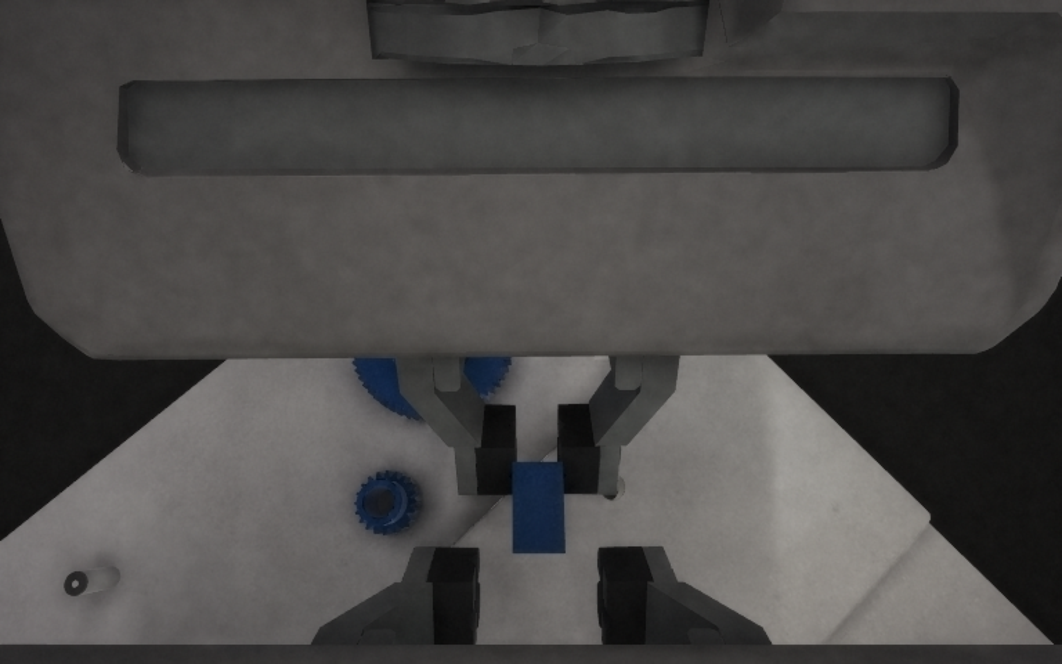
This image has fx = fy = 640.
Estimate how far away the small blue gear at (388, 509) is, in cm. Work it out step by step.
Real size: about 2.2 cm
Endpoints: (383, 473), (392, 533)
Apparent size = sqrt((392 - 383)^2 + (533 - 473)^2) = 61 px
Distance from the camera = focal length * real size / apparent size = 640 * 2.2 / 61 = 23.1 cm
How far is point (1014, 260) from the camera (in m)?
0.119
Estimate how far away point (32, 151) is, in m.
0.110
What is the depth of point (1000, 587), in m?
0.235
